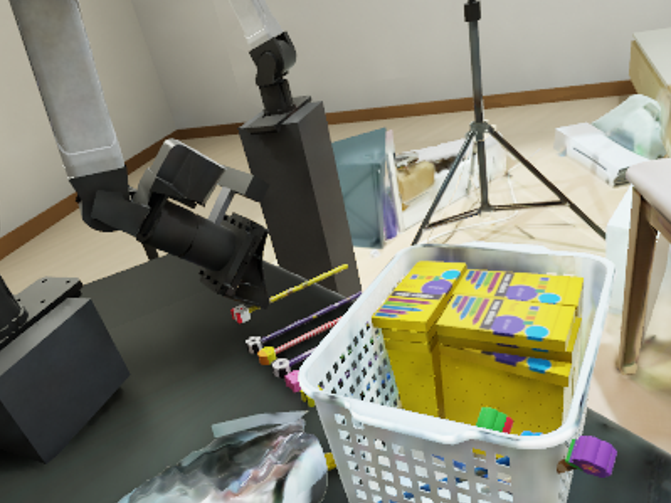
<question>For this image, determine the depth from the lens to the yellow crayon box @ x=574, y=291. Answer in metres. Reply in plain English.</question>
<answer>The camera is separated from the yellow crayon box @ x=574, y=291 by 0.461 m.</answer>
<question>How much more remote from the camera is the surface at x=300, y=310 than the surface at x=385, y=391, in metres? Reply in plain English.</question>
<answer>From the viewpoint, the surface at x=300, y=310 is farther than the surface at x=385, y=391 by approximately 0.296 m.</answer>
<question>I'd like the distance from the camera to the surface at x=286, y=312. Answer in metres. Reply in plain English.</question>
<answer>From the lens, the surface at x=286, y=312 is about 0.795 m away.</answer>
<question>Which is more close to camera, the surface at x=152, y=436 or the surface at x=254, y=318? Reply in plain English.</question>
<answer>Of the two, the surface at x=152, y=436 and the surface at x=254, y=318, the one nearest the camera is the surface at x=152, y=436.</answer>
